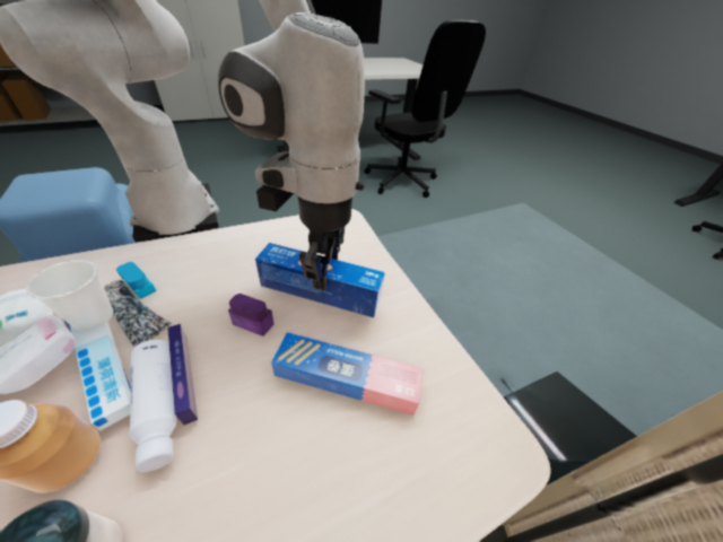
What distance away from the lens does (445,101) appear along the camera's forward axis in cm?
203.9

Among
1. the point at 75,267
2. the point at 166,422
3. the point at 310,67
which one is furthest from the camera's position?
the point at 75,267

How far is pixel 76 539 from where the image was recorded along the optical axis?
253mm

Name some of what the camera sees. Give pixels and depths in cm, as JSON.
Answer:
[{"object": "white small bottle", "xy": [149, 368], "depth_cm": 40.4}, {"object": "orange bottle", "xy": [62, 442], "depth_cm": 31.8}, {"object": "blue box", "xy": [364, 291], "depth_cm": 48.8}, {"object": "dark purple box", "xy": [184, 383], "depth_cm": 40.7}, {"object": "white cup", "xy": [63, 280], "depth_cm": 45.2}]

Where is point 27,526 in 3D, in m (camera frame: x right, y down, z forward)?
(-0.267, 0.204, 0.245)

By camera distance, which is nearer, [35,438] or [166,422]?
[35,438]

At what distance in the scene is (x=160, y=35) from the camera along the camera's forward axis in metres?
0.51

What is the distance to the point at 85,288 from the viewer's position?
0.42m

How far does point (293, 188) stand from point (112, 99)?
38.1 centimetres

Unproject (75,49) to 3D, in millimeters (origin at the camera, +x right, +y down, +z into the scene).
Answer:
(-410, -317, 438)

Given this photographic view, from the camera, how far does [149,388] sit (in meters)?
0.39

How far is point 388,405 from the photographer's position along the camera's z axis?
0.43m

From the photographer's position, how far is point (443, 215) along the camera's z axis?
230.7 centimetres

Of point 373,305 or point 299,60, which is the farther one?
point 373,305

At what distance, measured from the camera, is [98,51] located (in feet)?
1.50

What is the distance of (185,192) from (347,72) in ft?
1.70

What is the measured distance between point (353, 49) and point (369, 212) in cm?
197.7

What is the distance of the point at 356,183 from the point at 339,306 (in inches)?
8.77
